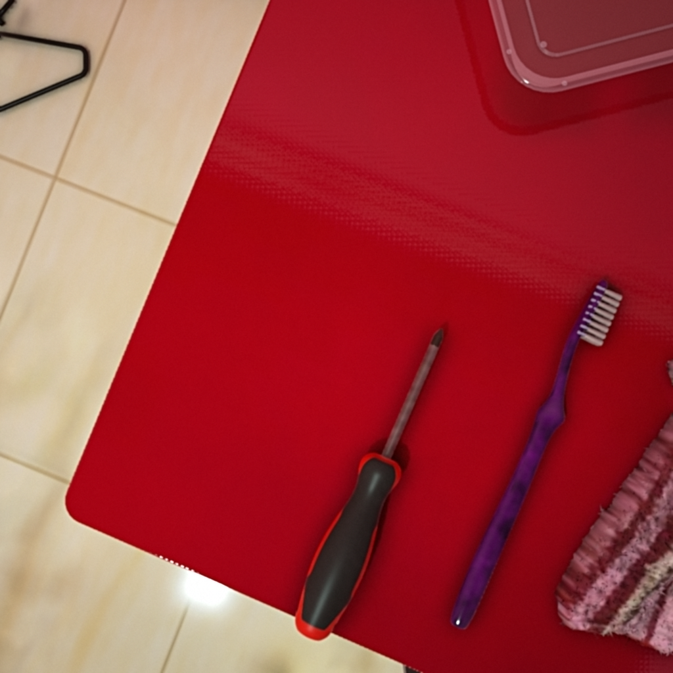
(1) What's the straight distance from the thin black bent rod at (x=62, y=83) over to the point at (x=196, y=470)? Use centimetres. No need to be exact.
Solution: 92 cm.
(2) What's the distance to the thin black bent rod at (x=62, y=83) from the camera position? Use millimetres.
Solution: 1145 mm.
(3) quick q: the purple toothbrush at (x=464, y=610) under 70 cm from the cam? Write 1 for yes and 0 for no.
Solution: 1
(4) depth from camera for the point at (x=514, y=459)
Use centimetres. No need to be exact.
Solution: 39 cm.
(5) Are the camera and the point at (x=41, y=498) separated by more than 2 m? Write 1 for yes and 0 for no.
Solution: 0
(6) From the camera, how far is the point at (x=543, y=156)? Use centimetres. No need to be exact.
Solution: 40 cm.
